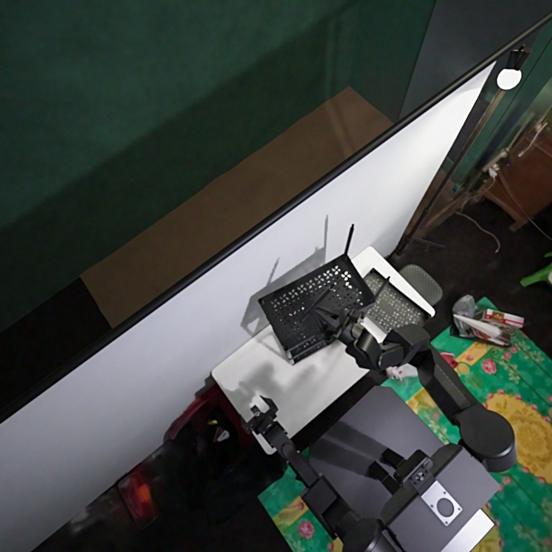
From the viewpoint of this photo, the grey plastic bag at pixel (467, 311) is 216 cm away.
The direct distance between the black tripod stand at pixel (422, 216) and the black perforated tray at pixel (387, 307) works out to 55 cm.
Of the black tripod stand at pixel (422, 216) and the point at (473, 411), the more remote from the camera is the black tripod stand at pixel (422, 216).
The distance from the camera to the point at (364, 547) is 82 cm.
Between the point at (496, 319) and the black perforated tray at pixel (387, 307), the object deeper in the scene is the point at (496, 319).
